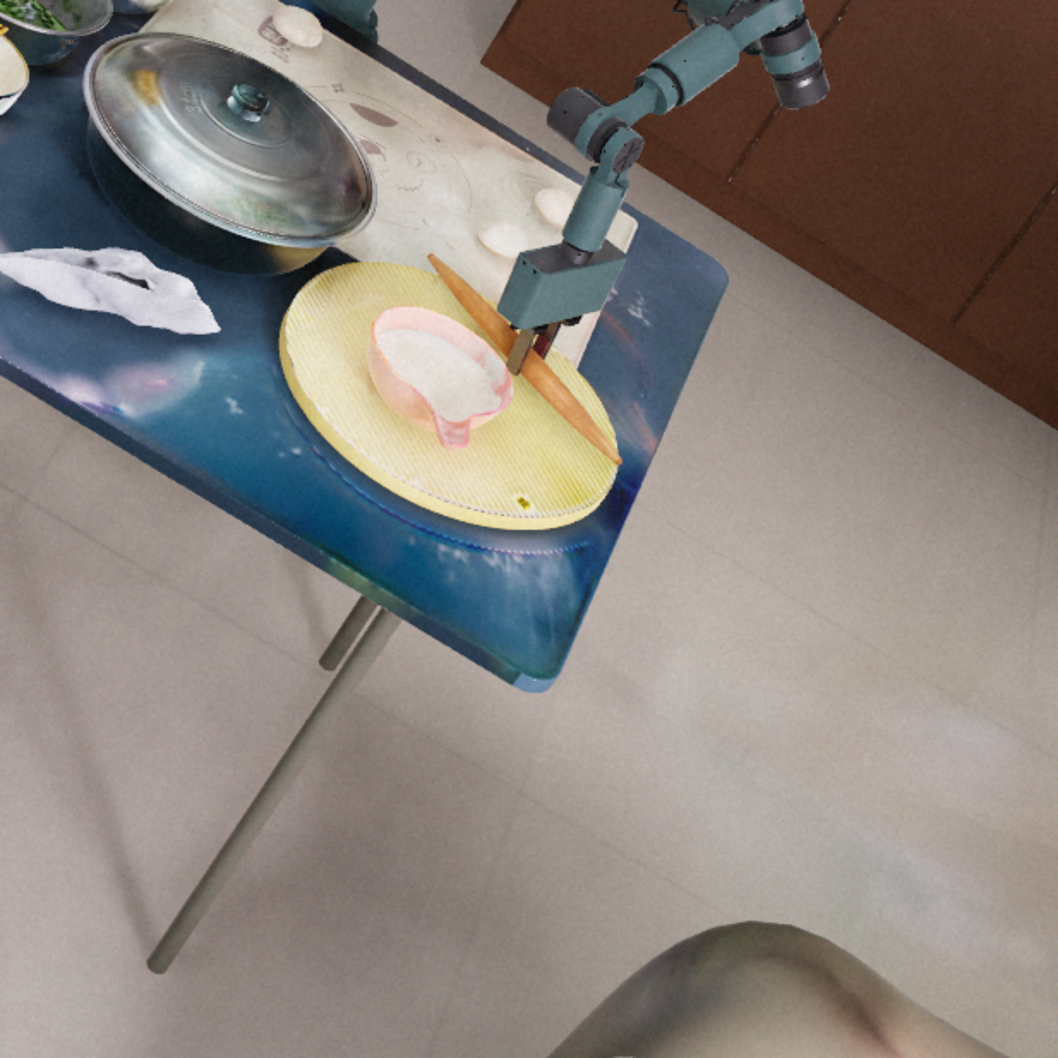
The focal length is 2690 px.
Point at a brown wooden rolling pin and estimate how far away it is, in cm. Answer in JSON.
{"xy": [535, 371], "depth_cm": 299.2}
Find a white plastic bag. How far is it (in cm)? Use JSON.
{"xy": [117, 288], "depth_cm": 268.0}
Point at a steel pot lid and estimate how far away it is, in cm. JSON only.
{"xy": [240, 162], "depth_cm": 285.5}
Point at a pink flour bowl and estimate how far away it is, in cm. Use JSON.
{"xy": [415, 348], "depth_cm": 290.2}
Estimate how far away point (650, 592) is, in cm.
429.6
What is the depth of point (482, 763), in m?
3.78
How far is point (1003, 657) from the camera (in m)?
4.70
